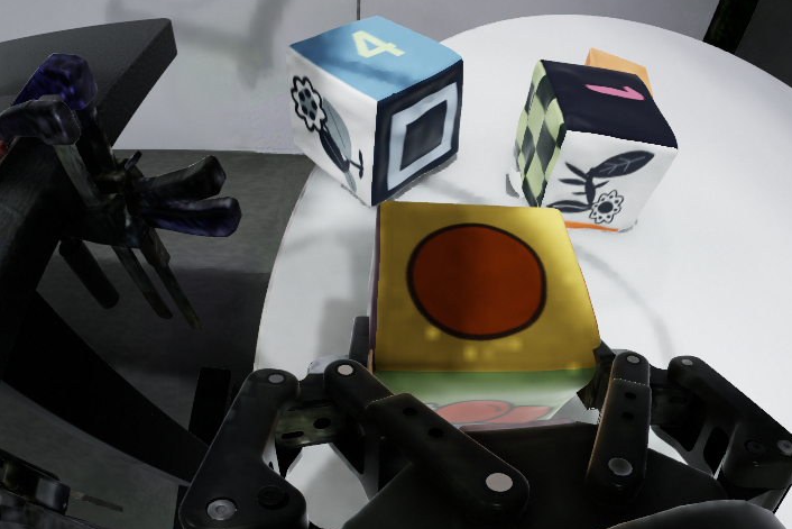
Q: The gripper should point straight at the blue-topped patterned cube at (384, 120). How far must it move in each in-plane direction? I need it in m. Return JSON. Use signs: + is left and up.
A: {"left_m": 0.031, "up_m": 0.081}
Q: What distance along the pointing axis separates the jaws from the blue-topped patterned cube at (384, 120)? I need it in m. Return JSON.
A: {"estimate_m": 0.071}
